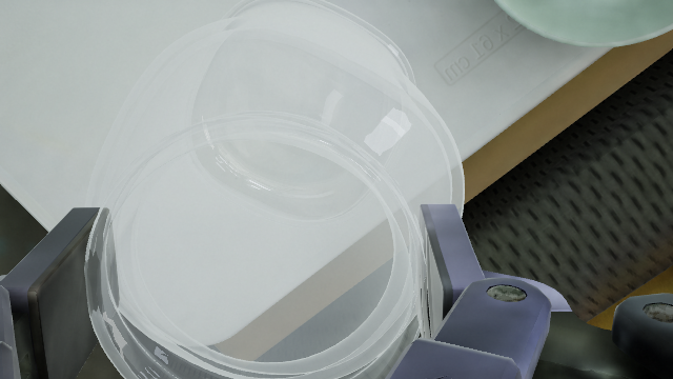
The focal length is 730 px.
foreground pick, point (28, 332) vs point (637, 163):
point (28, 332)
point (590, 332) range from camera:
100 millimeters
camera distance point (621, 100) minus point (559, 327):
470 millimeters
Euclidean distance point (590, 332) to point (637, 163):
467 millimeters
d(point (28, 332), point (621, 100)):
544 millimeters
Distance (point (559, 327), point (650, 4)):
346 millimeters
